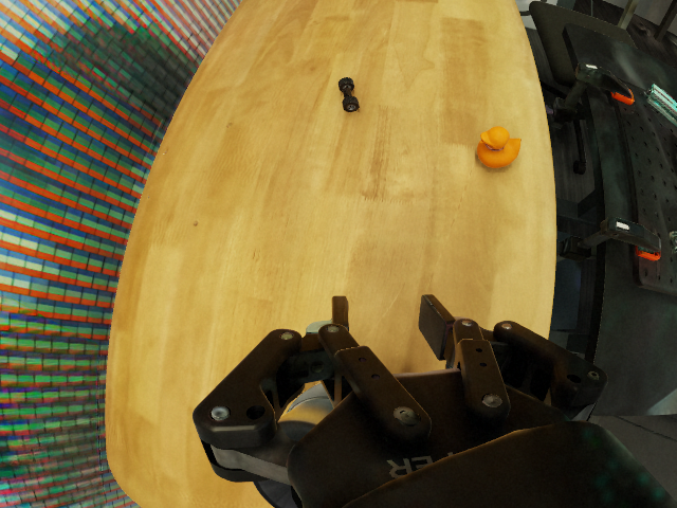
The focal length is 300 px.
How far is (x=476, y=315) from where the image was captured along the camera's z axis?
271 mm

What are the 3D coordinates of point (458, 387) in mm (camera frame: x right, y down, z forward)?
(38, 42, 83)

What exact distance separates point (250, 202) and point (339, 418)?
329 millimetres

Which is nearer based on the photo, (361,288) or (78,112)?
(361,288)

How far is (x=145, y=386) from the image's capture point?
349 mm

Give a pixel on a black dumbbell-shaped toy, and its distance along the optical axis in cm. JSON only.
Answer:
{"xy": [349, 103], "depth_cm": 33.7}

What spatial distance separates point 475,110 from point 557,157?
0.99m

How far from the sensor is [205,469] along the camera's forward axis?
0.987ft

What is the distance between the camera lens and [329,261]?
320 millimetres

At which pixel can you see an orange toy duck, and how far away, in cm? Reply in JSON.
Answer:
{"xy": [498, 153], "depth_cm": 27.5}

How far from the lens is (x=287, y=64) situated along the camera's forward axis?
1.343ft

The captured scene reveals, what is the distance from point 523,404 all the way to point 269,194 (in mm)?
342

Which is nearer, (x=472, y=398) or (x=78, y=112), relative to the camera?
(x=472, y=398)

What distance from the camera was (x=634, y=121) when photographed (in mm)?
235

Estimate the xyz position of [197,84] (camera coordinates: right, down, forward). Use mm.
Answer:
(-267, -321, 461)

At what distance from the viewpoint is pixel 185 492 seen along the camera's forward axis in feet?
0.98

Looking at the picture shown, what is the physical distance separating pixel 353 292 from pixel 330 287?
26 millimetres

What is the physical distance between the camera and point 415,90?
1.122ft

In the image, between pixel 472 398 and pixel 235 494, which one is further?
pixel 235 494
